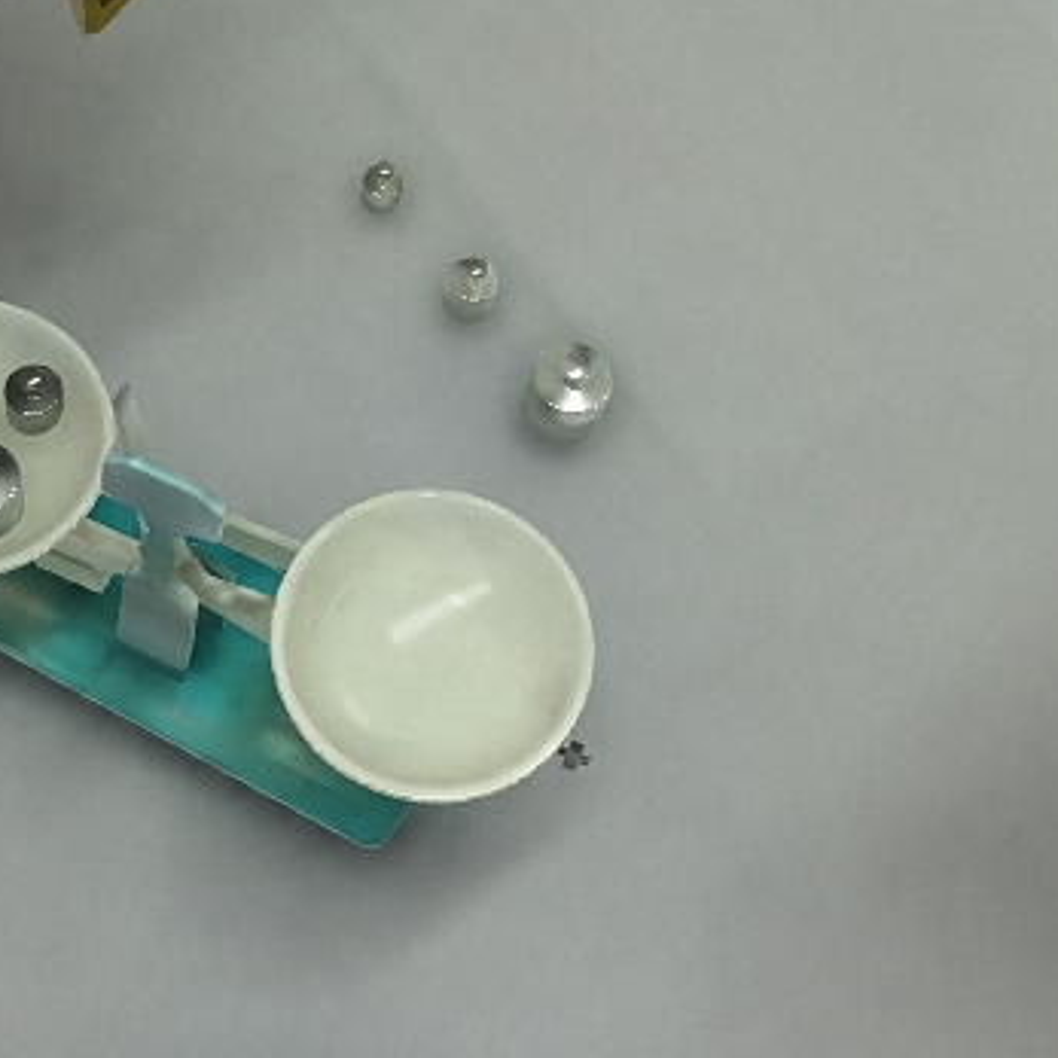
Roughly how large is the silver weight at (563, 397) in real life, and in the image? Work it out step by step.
Actual size ≈ 3.0 cm
Endpoints: (544, 441), (587, 344)
Size in the image = √((587 − 544)² + (441 − 344)²) = 106 px
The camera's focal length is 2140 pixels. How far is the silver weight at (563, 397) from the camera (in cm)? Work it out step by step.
Distance = focal length × actual size ÷ size in the image = 2140 × 3.0 ÷ 106 = 60.6 cm
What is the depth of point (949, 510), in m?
0.61
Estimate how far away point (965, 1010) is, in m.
0.55
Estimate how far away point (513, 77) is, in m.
0.66
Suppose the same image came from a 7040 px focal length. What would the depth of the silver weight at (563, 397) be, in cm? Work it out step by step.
Distance = focal length × actual size ÷ size in the image = 7040 × 3.0 ÷ 106 = 199.2 cm
